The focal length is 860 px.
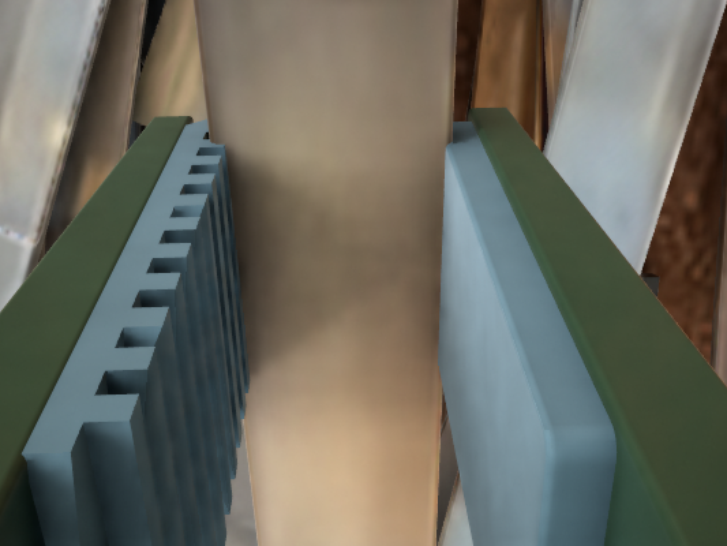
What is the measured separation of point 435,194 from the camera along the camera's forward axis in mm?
73

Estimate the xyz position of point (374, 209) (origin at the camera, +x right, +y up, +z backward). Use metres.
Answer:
(0.001, 0.005, -0.074)

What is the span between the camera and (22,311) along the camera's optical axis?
0.046 meters

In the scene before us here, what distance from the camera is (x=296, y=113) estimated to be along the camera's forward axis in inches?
2.71

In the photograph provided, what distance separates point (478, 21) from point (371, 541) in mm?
178

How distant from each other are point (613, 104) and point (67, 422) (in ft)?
0.610

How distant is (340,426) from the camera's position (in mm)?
86

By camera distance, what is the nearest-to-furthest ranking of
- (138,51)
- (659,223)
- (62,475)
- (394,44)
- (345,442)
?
(62,475) → (394,44) → (345,442) → (138,51) → (659,223)

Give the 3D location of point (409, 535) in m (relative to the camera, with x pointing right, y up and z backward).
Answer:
(0.005, -0.029, -0.095)

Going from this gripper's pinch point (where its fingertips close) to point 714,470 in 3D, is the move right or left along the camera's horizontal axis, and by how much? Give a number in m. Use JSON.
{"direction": "right", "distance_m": 0.016}

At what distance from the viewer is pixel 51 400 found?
0.039 m

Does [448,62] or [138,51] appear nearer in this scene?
[448,62]

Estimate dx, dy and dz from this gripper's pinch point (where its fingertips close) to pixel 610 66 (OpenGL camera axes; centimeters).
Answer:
(6.0, 4.5, -11.8)

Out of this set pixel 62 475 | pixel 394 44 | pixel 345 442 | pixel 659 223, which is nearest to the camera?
pixel 62 475

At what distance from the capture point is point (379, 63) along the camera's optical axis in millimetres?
67

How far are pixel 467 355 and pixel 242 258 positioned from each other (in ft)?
0.079

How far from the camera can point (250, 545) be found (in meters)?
0.223

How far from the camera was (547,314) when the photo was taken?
0.151 ft

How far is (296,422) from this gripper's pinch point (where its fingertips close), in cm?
1.9

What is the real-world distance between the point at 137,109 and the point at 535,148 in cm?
15.5

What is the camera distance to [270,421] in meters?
0.086

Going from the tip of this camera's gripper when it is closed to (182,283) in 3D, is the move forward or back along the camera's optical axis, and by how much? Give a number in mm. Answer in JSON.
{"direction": "back", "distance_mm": 32}

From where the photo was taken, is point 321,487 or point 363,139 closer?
point 363,139

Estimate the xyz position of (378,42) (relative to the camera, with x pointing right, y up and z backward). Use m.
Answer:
(0.001, 0.018, -0.066)

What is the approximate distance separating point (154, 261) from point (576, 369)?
26 millimetres

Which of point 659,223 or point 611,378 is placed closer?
point 611,378
